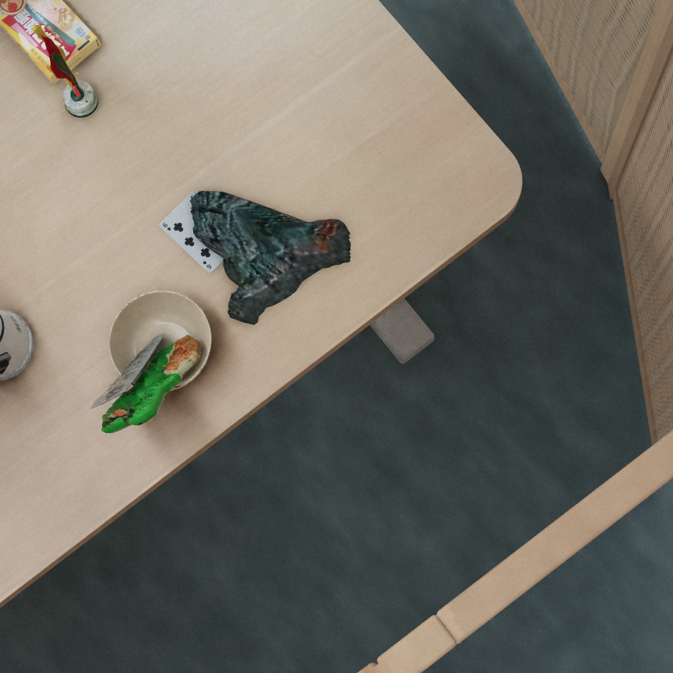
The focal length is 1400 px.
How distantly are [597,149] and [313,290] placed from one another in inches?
34.84

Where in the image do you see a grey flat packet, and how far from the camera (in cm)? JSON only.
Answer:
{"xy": [138, 364], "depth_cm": 154.4}

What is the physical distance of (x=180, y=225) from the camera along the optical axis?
64.33 inches

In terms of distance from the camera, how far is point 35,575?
61.12 inches

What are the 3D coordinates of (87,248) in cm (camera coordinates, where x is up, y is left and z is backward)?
(10.3, 29.2, -163.7)

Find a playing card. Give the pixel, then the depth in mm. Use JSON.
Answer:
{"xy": [178, 221], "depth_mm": 1635}

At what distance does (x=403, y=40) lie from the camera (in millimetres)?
1674

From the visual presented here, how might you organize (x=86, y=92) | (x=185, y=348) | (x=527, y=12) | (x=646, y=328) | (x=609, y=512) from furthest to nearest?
(x=527, y=12) → (x=646, y=328) → (x=86, y=92) → (x=185, y=348) → (x=609, y=512)

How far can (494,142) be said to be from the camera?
163.7 cm

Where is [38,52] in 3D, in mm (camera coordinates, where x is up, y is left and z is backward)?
(341, 358, -1673)

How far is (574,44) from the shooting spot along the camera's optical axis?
7.214 feet

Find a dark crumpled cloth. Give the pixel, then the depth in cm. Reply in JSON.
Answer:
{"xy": [269, 272], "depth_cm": 160.1}

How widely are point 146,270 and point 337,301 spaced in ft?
0.745

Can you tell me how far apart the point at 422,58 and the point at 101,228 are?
431 mm

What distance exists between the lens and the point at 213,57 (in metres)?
1.683

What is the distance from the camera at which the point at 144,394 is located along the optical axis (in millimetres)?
1501

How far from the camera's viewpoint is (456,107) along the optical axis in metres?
1.650

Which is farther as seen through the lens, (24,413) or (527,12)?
(527,12)

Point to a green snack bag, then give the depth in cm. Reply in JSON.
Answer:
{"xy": [147, 396], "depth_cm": 149.8}

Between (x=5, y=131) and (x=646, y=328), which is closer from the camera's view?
(x=5, y=131)

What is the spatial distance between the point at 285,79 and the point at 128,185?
0.743 ft
